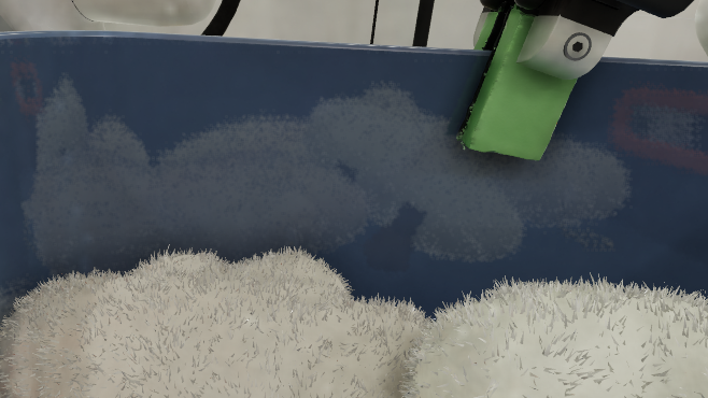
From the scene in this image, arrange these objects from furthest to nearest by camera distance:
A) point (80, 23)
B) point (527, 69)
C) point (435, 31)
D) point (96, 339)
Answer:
point (435, 31) > point (80, 23) > point (527, 69) > point (96, 339)

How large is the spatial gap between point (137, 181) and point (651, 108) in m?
0.15

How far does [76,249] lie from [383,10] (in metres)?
0.96

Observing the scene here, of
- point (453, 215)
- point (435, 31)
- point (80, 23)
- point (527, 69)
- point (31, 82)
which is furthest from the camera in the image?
point (435, 31)

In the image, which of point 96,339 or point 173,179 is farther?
point 173,179

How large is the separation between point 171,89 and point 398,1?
3.123 ft

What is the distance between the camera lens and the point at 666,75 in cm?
17.0

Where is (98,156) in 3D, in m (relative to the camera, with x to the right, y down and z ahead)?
(-0.069, -0.011, 0.145)

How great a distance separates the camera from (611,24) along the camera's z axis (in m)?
0.14

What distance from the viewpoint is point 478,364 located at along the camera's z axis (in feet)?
0.24

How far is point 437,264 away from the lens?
178 millimetres

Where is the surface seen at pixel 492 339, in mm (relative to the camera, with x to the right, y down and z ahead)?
(18, 19, 77)

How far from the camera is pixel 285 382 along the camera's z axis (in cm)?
9.2

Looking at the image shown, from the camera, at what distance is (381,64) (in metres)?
0.15

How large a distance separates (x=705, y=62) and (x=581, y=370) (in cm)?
13.8

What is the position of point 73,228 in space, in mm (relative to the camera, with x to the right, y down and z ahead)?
(-76, 8, 146)

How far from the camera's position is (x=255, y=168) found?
157 millimetres

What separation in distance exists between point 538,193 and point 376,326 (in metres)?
0.09

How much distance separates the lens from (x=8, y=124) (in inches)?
4.96

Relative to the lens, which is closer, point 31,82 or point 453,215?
point 31,82

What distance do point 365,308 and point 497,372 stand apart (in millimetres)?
47

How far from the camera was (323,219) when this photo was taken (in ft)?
0.55
